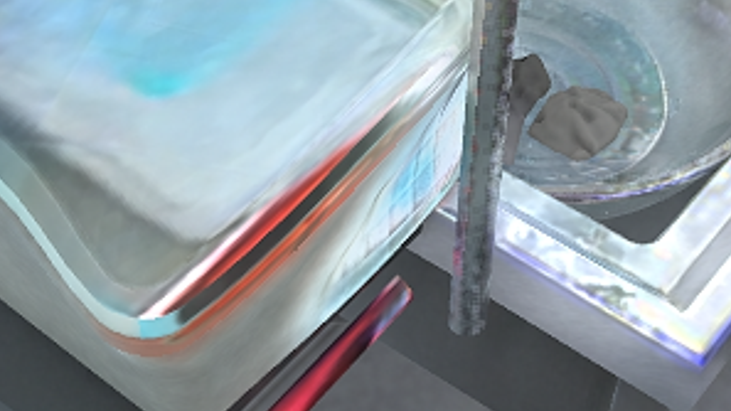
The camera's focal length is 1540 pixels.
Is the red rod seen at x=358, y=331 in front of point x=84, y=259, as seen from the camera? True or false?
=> False
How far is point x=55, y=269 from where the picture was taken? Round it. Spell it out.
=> Seventy-five centimetres
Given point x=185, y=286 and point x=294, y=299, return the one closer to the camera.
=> Point x=185, y=286
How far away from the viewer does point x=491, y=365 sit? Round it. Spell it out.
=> One hundred sixteen centimetres
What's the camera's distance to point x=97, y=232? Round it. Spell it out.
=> Seventy-six centimetres
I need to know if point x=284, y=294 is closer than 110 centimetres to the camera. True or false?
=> True
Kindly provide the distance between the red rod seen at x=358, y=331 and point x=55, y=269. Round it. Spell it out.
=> Twenty-five centimetres
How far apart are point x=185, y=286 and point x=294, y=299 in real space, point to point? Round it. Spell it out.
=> Thirteen centimetres
